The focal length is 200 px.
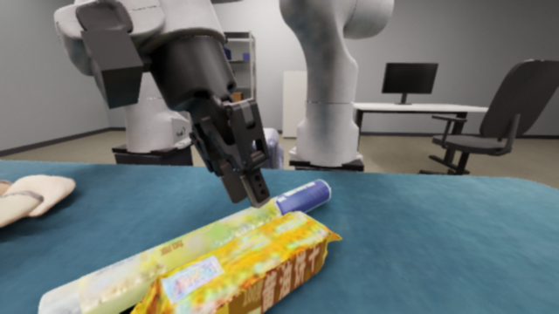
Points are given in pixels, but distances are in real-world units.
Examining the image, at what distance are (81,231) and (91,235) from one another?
0.019 m

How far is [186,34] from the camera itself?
17.3cm

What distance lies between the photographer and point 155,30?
6.22 inches

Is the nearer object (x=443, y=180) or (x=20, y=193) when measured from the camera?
(x=20, y=193)

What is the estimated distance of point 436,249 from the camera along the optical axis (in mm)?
232

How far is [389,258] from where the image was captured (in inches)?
8.64

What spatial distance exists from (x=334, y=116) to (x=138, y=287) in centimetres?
40.9

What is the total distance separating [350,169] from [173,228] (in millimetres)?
368

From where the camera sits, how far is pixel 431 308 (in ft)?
0.557

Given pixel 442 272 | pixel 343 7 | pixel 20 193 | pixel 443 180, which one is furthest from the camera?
pixel 443 180

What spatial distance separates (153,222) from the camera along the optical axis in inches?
10.73

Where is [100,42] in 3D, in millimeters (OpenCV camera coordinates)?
(-116, -74, 130)

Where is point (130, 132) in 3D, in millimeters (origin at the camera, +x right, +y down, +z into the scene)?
(-398, -66, 538)

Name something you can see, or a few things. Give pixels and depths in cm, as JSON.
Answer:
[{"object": "cream cloth", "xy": [40, 188], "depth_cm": 28.7}, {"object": "yellow biscuit packet", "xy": [196, 288], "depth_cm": 13.9}]

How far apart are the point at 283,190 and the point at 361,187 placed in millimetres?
148

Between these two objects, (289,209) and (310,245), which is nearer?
(310,245)

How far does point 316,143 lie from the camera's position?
0.463 m

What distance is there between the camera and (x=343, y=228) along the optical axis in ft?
0.876
